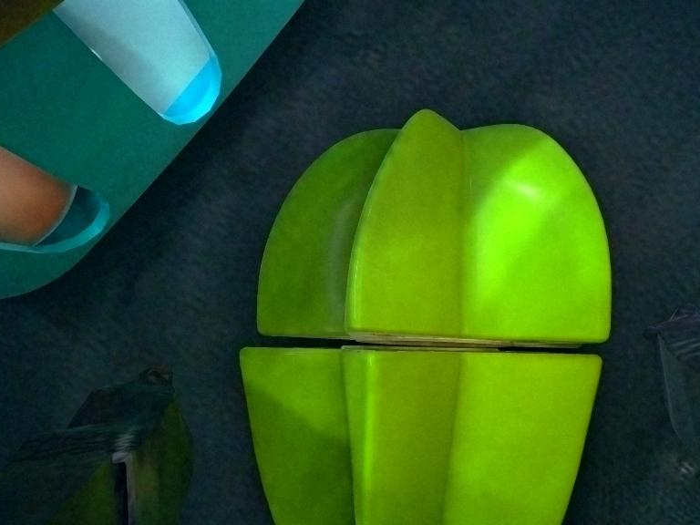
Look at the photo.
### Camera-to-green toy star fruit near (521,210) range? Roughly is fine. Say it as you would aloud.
fourteen centimetres

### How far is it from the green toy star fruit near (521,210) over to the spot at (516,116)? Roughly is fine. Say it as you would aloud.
five centimetres

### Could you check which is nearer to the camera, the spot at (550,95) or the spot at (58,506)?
the spot at (58,506)

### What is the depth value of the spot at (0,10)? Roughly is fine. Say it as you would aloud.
seven centimetres

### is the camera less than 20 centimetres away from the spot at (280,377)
yep

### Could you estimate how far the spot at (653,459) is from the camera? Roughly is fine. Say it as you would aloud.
seventeen centimetres

